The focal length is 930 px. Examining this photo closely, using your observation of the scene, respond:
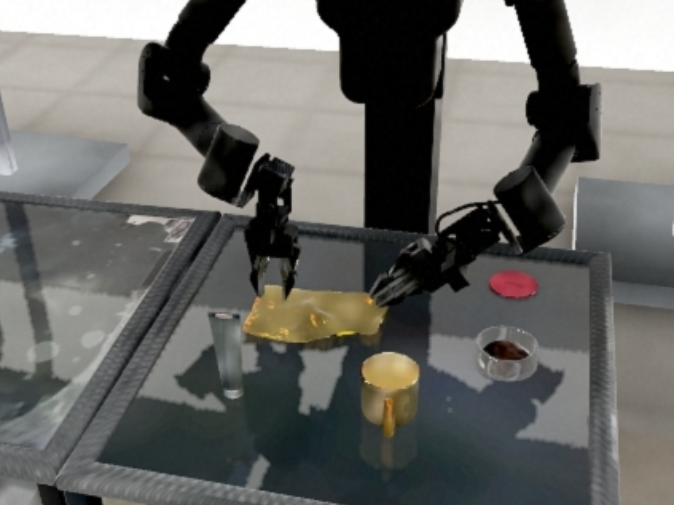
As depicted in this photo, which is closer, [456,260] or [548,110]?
[456,260]

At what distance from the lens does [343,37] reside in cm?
170.7

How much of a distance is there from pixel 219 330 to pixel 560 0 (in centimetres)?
81.5

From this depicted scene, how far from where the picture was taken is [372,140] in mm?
2017

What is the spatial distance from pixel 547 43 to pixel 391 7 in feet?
0.932

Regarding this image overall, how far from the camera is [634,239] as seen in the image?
316.2cm

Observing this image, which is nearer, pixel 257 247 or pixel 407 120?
pixel 257 247

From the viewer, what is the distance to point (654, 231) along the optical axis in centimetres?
320.6

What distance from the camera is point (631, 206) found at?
3.357m

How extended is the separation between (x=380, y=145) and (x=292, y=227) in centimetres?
42.5

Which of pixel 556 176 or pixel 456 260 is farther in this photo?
pixel 556 176

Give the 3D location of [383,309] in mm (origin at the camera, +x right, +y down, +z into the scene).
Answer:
(86, 107, 1732)

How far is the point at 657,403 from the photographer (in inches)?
101.51

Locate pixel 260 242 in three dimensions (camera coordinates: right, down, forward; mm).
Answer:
(-127, -16, 1547)

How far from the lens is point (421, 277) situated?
63.10 inches

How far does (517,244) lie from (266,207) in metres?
0.429

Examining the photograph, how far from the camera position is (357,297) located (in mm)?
1767
